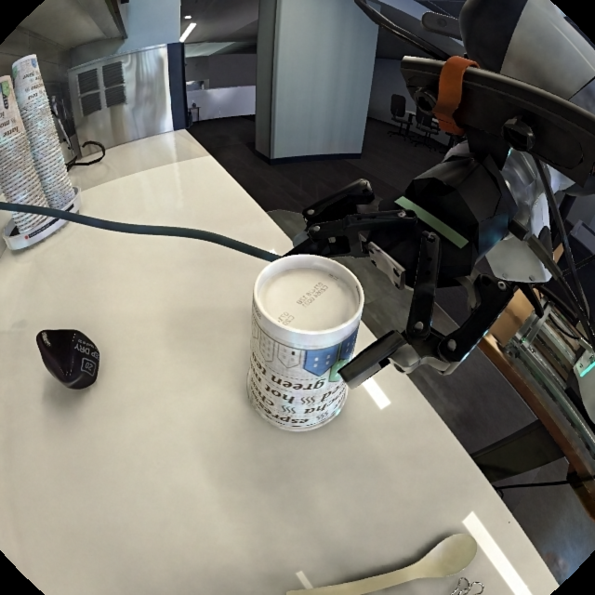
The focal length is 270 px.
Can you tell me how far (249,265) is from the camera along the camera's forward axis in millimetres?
333

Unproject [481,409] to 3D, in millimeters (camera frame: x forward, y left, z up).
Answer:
(1037, -911, -556)

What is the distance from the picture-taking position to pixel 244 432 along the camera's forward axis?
19.2 centimetres

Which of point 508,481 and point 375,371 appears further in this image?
point 508,481

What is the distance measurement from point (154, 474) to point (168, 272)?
0.238 metres

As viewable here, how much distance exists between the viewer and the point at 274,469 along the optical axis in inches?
6.79

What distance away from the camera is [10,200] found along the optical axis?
0.909ft

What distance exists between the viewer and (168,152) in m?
0.717

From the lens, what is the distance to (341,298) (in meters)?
0.152

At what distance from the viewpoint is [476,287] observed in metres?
0.123

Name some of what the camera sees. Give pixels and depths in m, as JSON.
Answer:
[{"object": "cord", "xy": [220, 240], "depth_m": 0.238}, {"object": "spoon", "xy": [462, 546], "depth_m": 0.114}]

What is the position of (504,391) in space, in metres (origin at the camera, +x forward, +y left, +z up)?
(1.096, -1.125, -0.513)

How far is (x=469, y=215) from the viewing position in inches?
5.18

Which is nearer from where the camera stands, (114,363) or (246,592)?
(246,592)

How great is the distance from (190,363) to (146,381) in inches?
1.83

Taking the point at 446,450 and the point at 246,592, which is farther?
the point at 446,450

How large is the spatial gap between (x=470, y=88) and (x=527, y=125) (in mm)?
39

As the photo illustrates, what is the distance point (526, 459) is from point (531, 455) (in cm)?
2.2
